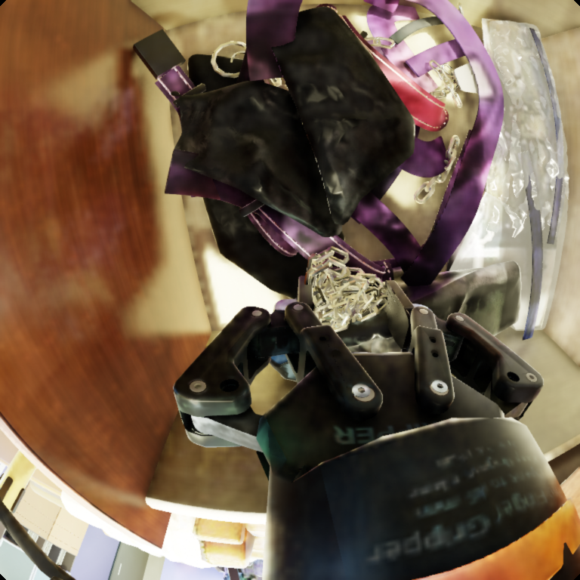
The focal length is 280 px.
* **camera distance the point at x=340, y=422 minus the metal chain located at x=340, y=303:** -86 millimetres
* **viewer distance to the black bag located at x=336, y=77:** 106 millimetres
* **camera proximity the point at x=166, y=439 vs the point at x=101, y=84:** the point at x=101, y=84
